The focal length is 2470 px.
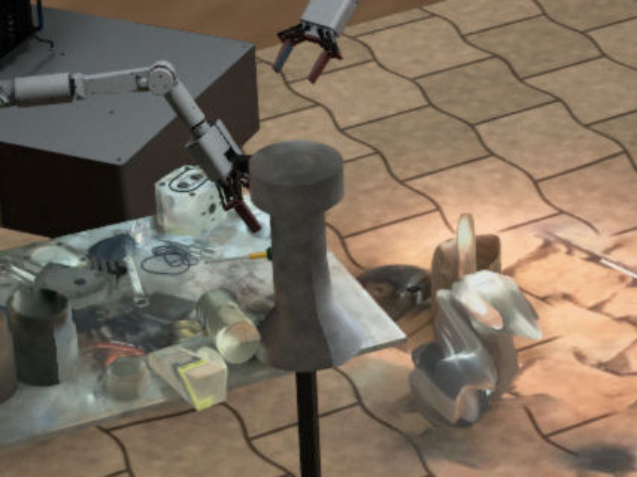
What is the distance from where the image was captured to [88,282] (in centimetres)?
428.2

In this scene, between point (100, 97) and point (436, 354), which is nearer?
point (436, 354)

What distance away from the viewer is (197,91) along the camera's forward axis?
481.2 cm

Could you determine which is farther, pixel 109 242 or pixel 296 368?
pixel 109 242

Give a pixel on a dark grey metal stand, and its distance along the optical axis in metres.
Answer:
[275, 181], 3.915 metres

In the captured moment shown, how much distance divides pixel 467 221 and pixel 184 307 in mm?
619

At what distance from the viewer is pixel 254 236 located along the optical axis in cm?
443.9

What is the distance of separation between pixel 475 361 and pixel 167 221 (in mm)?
610

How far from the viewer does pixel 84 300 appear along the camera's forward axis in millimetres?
4248

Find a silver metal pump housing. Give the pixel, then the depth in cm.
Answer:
(196, 210), 442.2 cm

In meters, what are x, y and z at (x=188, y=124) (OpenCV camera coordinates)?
(-0.230, -0.202, 4.367)

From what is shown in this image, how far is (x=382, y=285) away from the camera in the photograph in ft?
16.019

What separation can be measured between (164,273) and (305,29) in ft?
2.138

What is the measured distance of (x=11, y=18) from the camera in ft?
15.989

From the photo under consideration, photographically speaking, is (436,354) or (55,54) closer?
(436,354)

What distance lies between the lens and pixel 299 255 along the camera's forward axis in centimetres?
400.3

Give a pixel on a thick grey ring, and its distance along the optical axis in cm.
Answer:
[127, 382], 399.5 cm

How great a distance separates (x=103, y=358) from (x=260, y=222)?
18.07 inches

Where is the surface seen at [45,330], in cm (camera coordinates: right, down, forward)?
(-44.3, 14.9, 400.1)

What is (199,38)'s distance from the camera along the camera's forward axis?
5022 millimetres
